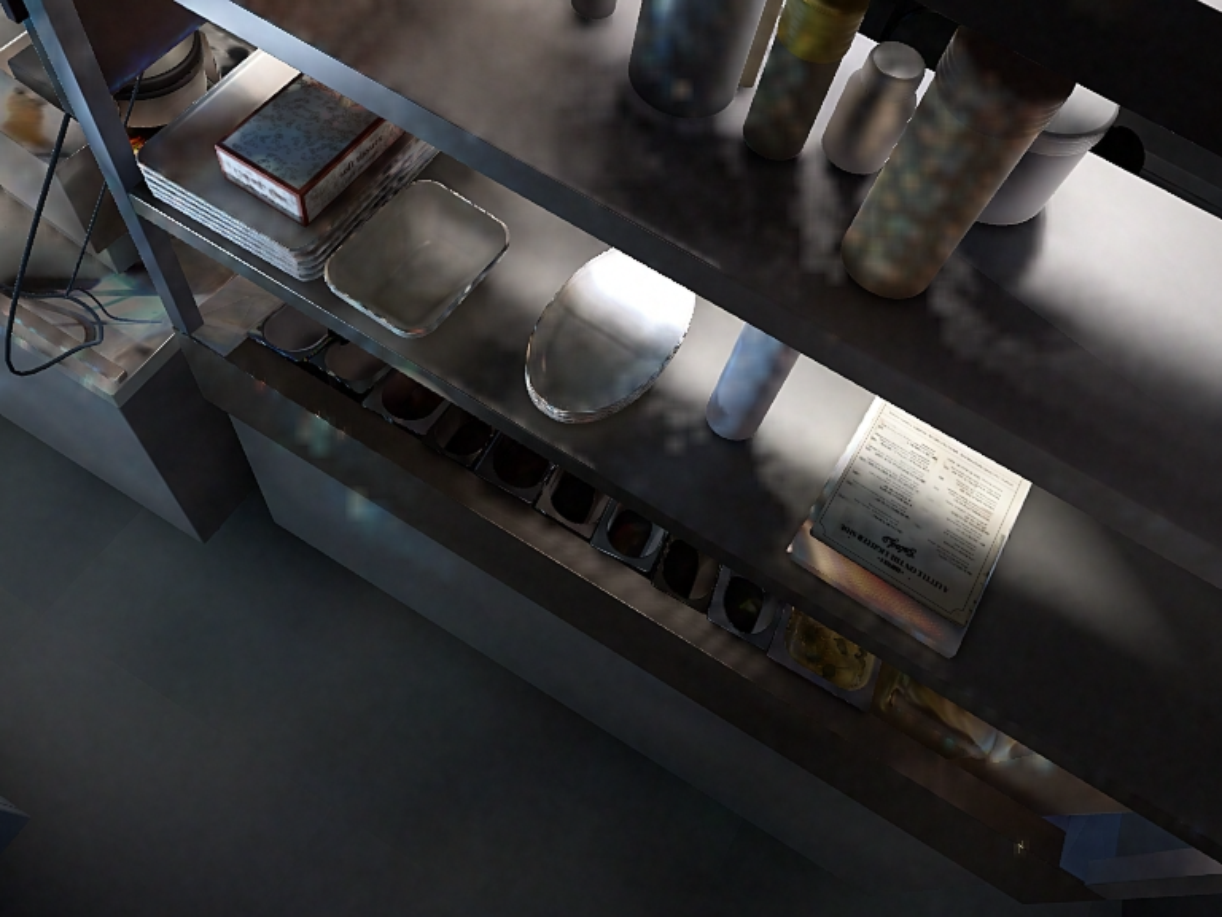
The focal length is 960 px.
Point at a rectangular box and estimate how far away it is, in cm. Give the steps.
Pixel: (287, 163)
Endpoints: (264, 102), (346, 188)
Size in pixels = √((346 − 264)² + (188 − 102)²) = 119 px
True size ≈ 12.8 cm
Distance = focal length × true size / size in pixels = 960 × 12.8 / 119 = 103.3 cm
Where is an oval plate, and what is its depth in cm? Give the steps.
Pixel: (605, 351)
Endpoints: (545, 307), (658, 370)
Size in pixels = √((658 − 545)² + (370 − 307)²) = 129 px
True size ≈ 15.0 cm
Distance = focal length × true size / size in pixels = 960 × 15.0 / 129 = 111.6 cm
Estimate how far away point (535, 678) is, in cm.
196.4
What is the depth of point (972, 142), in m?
0.580
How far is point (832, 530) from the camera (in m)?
1.055
